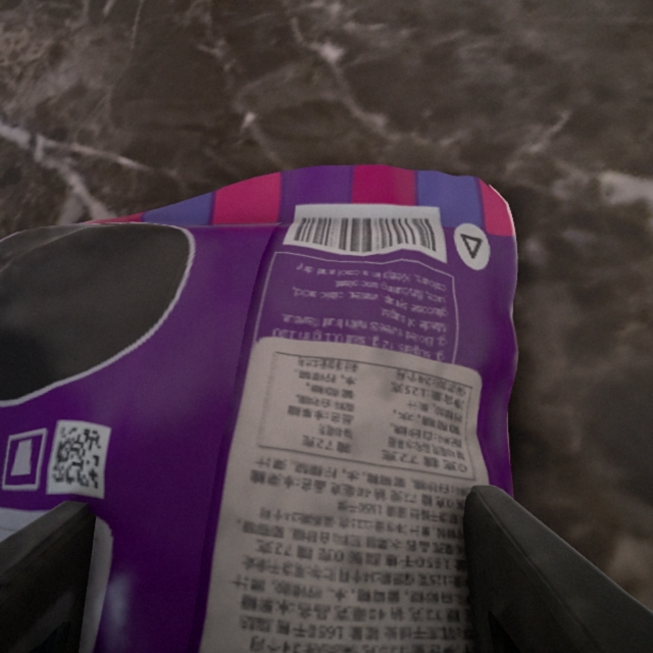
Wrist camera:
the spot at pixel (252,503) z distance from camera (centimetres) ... 7.5
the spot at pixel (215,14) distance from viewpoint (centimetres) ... 17.6
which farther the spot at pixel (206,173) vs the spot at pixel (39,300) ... spot at pixel (206,173)
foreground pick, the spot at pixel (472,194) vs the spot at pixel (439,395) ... spot at pixel (439,395)
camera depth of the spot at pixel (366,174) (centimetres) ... 11.4
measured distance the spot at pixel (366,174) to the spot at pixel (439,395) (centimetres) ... 5.1
